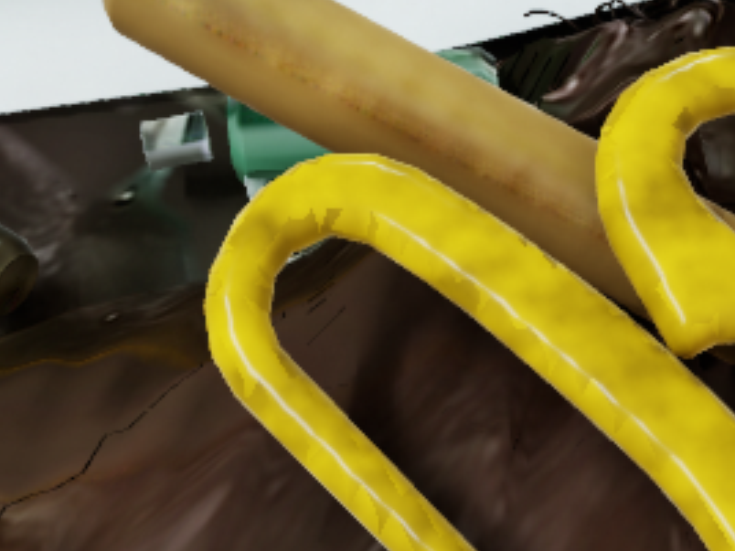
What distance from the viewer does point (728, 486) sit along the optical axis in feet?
0.694

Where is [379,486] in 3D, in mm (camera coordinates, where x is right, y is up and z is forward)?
(2, -26, 213)

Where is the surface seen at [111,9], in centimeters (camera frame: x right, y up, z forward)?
(-3.8, 3.9, 25.4)

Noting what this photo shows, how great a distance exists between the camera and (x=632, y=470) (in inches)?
9.20

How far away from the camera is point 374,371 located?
0.826ft

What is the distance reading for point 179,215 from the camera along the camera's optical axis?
1.057 feet

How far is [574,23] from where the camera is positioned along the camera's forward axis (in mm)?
349

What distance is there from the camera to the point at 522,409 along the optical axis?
0.794ft

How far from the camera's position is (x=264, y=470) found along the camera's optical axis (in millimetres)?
249

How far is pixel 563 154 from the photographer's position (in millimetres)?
243

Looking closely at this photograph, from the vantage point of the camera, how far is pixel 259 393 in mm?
221

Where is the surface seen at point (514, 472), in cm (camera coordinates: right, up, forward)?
(2.1, -2.8, 23.7)
